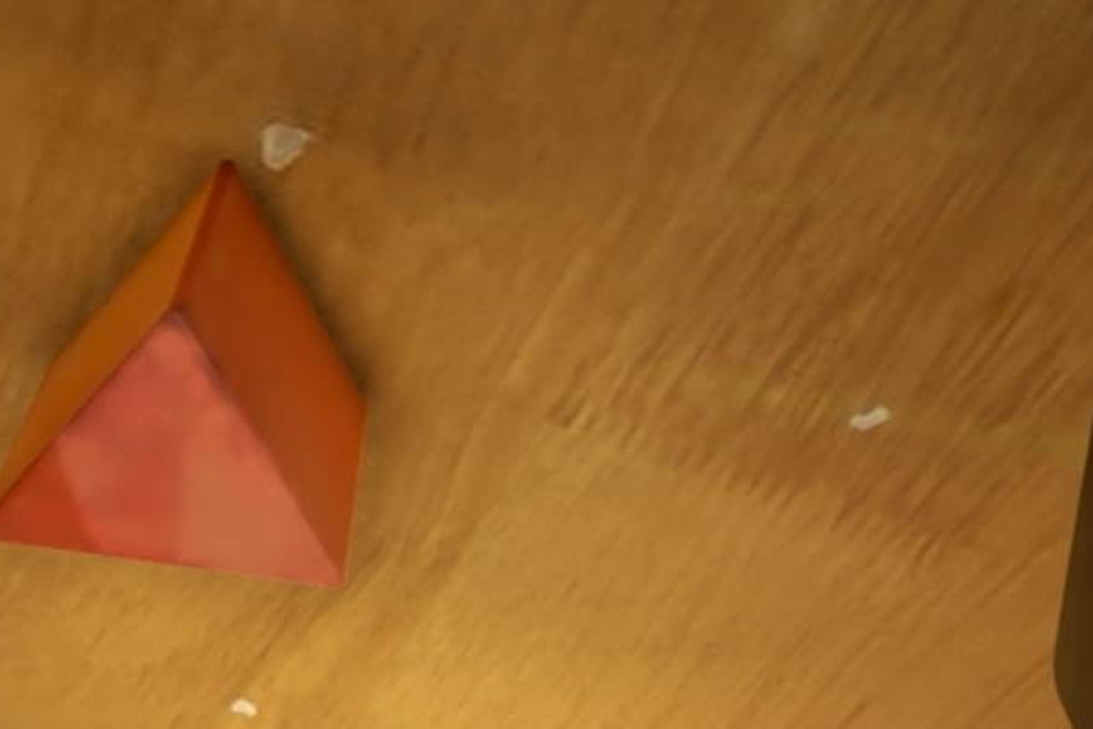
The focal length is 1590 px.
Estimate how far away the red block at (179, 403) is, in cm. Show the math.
Physical size: about 5.2 cm
Edges: (158, 562), (212, 171)
Size in pixels = sqrt((212 - 158)^2 + (562 - 171)^2) = 395 px
Distance = focal length * physical size / size in pixels = 1590 * 5.2 / 395 = 20.9 cm
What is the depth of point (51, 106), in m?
0.215
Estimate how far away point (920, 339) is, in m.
0.238
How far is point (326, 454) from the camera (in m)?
0.218
